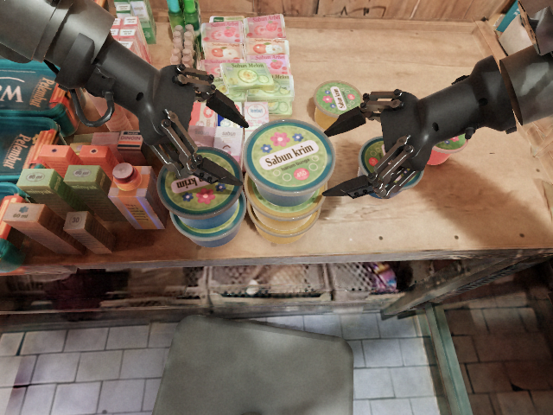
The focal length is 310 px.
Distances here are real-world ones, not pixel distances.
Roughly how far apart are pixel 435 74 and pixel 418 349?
1005 mm

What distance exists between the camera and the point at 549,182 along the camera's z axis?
0.615 meters

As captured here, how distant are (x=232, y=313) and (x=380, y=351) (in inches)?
23.51

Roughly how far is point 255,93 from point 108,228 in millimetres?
360

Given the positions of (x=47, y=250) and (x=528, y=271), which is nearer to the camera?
(x=47, y=250)

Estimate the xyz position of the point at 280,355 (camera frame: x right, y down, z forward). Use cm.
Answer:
(1.2, 45.1, 94.7)

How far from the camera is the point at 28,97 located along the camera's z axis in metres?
0.551

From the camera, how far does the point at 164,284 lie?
1.141m

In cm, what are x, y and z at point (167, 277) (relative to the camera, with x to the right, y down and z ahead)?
(-40.5, 26.1, 115.1)

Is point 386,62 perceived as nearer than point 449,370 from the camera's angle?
Yes

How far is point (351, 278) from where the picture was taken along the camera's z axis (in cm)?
116.8

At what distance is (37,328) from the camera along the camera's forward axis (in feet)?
3.846

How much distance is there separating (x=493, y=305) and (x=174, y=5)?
1.544 m

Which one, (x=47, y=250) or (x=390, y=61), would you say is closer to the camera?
(x=47, y=250)

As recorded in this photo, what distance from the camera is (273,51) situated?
0.679m

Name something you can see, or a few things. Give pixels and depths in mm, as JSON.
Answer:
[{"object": "apple soap", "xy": [253, 48], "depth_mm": 669}, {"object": "brown box", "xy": [95, 233], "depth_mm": 441}, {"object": "melon soap", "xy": [238, 79], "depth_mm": 597}]

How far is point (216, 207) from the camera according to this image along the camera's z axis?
407 mm

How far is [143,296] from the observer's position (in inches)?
43.95
